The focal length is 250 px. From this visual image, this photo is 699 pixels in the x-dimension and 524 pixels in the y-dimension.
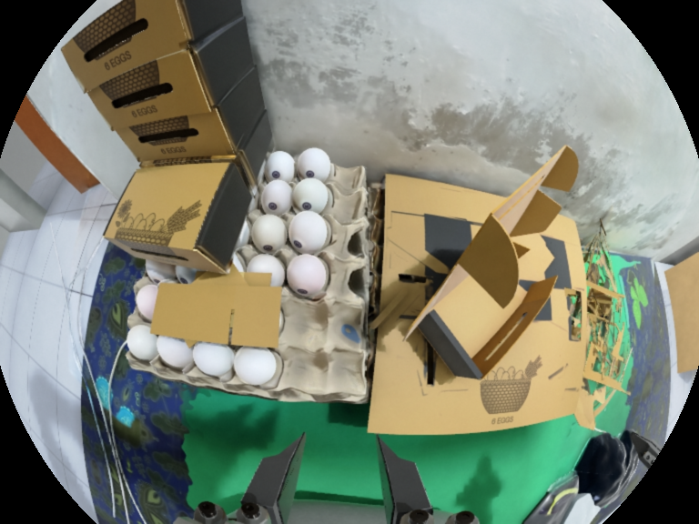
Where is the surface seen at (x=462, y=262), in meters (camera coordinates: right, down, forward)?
(0.074, 0.000, 0.152)

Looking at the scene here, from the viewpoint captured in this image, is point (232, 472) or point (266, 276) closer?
point (266, 276)

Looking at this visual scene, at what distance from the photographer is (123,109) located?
0.450ft

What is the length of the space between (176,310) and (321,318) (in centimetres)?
15.4

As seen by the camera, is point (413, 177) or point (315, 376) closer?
point (315, 376)

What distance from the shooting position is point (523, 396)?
0.253 metres

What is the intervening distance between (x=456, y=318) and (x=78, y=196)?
4.349 feet

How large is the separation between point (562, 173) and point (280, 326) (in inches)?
12.93

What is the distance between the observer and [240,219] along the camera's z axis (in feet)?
0.784

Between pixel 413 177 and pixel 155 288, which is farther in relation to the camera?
pixel 413 177

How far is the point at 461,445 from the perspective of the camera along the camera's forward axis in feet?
1.175

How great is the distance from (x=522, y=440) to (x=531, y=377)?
267 millimetres

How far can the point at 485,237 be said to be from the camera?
122mm

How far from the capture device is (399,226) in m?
0.337

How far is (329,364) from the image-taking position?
254 mm

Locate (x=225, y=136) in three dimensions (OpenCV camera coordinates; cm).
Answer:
(-11.4, -11.5, 19.2)

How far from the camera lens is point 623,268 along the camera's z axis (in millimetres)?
524
